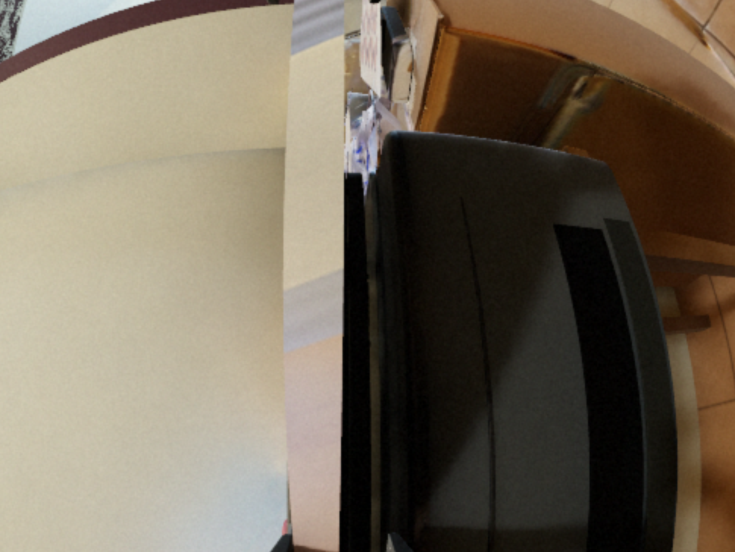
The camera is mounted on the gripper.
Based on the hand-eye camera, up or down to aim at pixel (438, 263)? Up.
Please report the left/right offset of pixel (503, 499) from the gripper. 6.5 cm to the right.
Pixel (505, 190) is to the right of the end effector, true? Yep.
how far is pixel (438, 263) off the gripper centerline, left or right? 4.3 cm to the right.
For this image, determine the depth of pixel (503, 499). Approximately 11.4 cm.
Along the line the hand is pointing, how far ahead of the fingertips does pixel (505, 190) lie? Approximately 8.5 cm.
